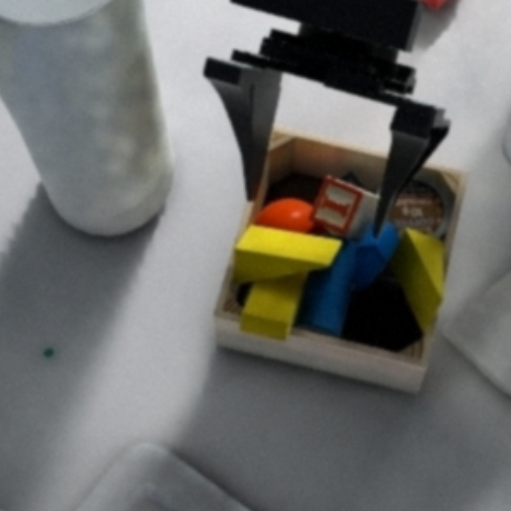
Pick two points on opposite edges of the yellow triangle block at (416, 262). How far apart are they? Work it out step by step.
Physical size ≈ 5.6 cm
Edges: (416, 231), (416, 319)
Size in pixels = 319 − 231 = 88 px
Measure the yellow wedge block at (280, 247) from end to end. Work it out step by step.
Physical size ≈ 6.0 cm
Edges: (234, 256), (331, 238)
Size in pixels = √((331 − 234)² + (256 − 238)²) = 99 px
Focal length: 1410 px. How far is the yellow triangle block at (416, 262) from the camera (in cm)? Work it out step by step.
Depth = focal length × physical size / size in pixels = 1410 × 5.6 / 88 = 89.7 cm
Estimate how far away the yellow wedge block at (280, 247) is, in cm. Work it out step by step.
Depth = focal length × physical size / size in pixels = 1410 × 6.0 / 99 = 85.5 cm
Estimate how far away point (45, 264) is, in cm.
91.4
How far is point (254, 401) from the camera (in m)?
0.89
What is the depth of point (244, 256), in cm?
85.4
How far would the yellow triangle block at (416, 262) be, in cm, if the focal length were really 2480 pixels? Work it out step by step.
Depth = focal length × physical size / size in pixels = 2480 × 5.6 / 88 = 157.8 cm
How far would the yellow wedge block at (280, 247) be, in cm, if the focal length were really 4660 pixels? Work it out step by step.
Depth = focal length × physical size / size in pixels = 4660 × 6.0 / 99 = 282.4 cm
